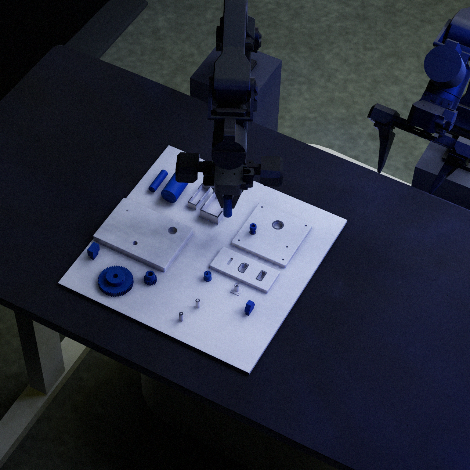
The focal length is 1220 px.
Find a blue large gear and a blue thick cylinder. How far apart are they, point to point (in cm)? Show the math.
Blue large gear: at (123, 277), depth ≈ 213.6 cm
Blue thick cylinder: at (174, 190), depth ≈ 225.3 cm
Gap in the image plane ≈ 17.9 cm
Depth gap = 225.3 - 213.6 = 11.7 cm
Straight-line distance = √(gap in the image plane² + depth gap²) = √(17.9² + 11.7²) = 21.4 cm
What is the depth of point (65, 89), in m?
2.469
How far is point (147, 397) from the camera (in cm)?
292.6
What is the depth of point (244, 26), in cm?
205.0
